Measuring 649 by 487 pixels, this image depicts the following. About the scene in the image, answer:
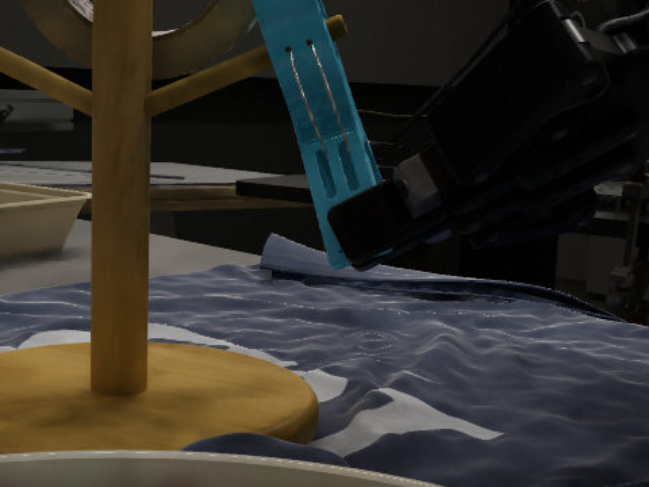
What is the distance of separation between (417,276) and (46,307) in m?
0.257

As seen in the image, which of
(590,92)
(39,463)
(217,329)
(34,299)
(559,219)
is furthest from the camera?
(34,299)

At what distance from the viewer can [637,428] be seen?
42.4 centimetres

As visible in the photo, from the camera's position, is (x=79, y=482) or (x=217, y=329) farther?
(x=217, y=329)

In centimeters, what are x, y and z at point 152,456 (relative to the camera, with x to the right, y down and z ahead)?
(-2.8, 3.5, 16.2)

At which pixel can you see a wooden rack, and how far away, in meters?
(2,399), 0.386 meters

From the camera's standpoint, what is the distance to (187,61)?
415mm

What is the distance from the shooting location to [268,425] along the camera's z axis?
0.371 metres

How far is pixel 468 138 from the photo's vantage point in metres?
0.320

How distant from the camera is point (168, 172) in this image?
1.997 meters

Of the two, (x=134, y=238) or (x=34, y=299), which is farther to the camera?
(x=34, y=299)

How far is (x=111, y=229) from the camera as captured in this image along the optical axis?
0.388m

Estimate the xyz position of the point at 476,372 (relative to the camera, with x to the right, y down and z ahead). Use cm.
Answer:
(7.6, 6.4, 49.8)

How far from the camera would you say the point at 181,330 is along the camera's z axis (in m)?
0.555

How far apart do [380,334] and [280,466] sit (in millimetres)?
422

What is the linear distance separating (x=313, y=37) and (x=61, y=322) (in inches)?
10.66

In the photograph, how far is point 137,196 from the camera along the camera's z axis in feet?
1.277

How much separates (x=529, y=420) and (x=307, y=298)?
262 millimetres
